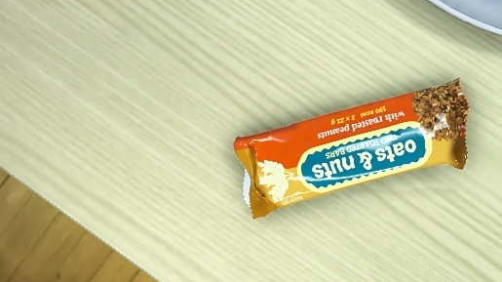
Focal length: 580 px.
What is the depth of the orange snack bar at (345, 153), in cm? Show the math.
True span ≈ 11.5 cm
Edge pixels: (243, 181), (466, 121)
Apparent span = √((466 - 243)² + (181 - 121)²) = 231 px
Depth = focal length · true span / apparent span = 580 · 11.5 / 231 = 28.9 cm
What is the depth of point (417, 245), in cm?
29.6
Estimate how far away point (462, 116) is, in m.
0.281
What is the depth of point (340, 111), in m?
0.290
